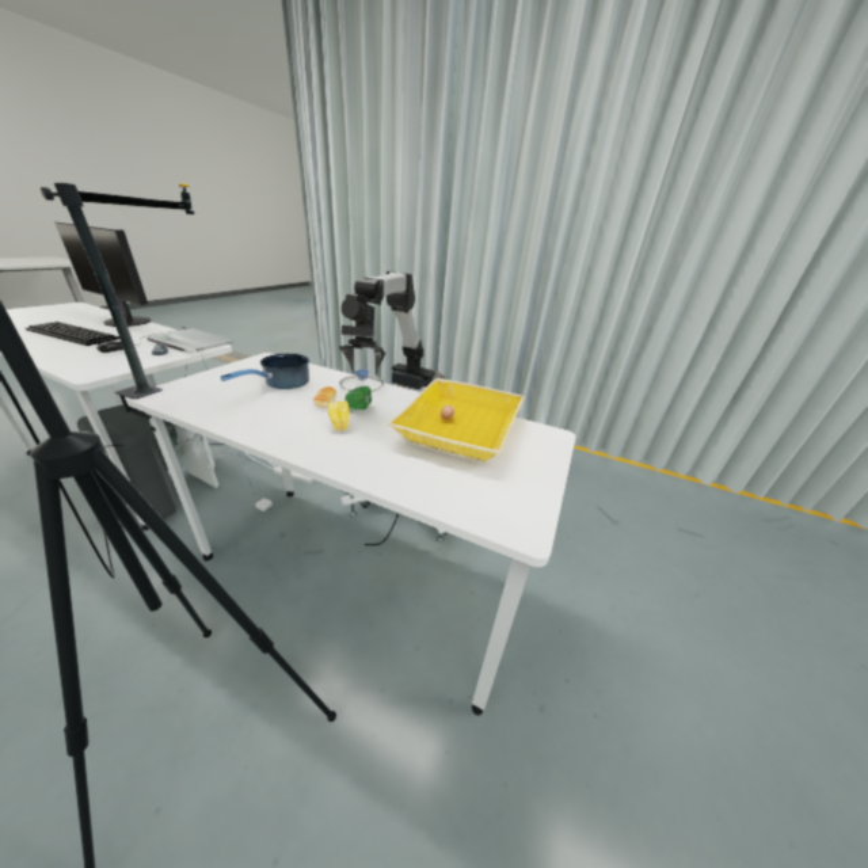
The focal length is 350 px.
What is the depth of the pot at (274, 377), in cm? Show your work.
True size ≈ 25.6 cm
Opposite edges: (233, 371), (308, 371)
Size in the image = 308 − 233 = 75 px
Distance = focal length × true size / size in the image = 350 × 25.6 / 75 = 119.5 cm
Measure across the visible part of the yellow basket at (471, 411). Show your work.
True size ≈ 32.5 cm
Opposite edges: (408, 404), (509, 431)
Size in the image = √((509 − 408)² + (431 − 404)²) = 105 px
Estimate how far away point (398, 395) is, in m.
1.323
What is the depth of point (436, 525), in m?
0.781
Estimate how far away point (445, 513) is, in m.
0.792
